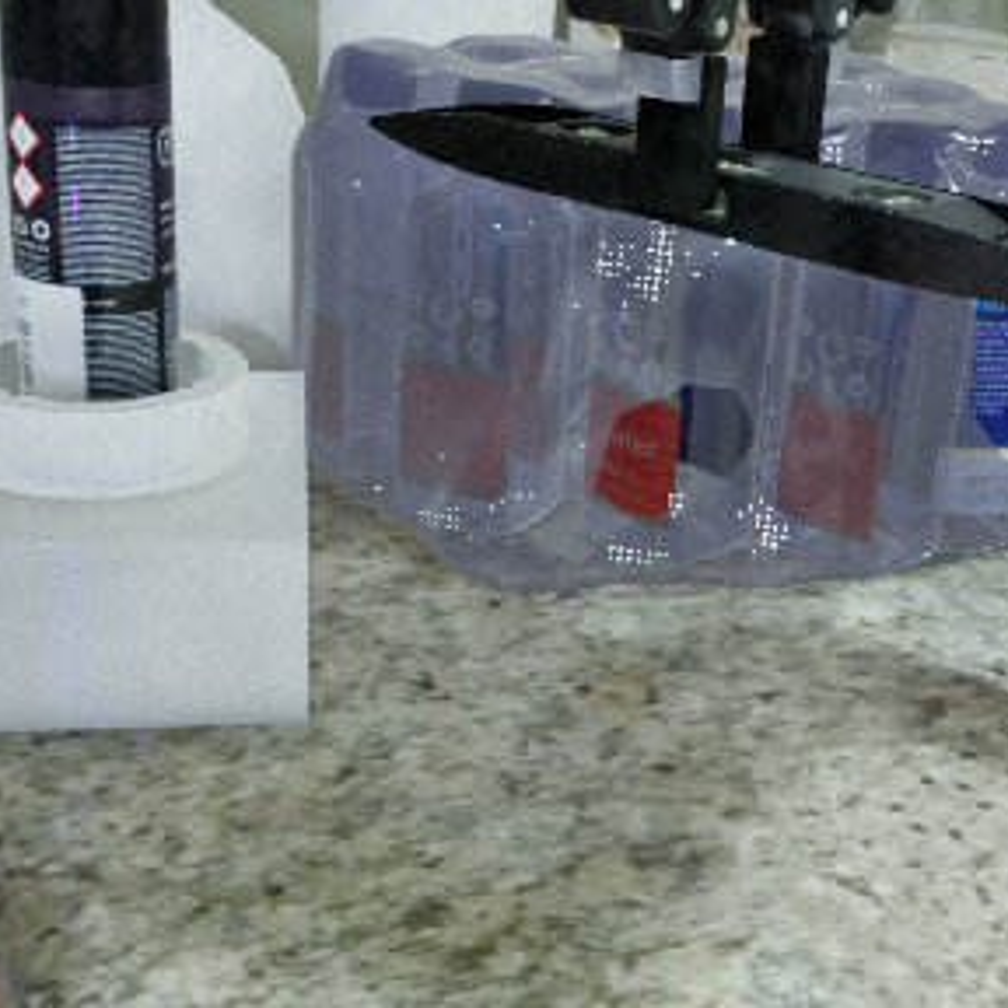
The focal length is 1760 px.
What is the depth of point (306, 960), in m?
0.465
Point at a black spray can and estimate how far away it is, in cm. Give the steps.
Position in the image: (99, 306)
Opposite edges: (11, 239), (174, 234)
Size in pixels = sqrt((174 - 11)^2 + (239 - 234)^2) = 163 px
True size ≈ 5.1 cm
Distance = focal length * true size / size in pixels = 1760 * 5.1 / 163 = 55.1 cm
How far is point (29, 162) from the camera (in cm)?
55.2
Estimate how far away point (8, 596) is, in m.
0.539
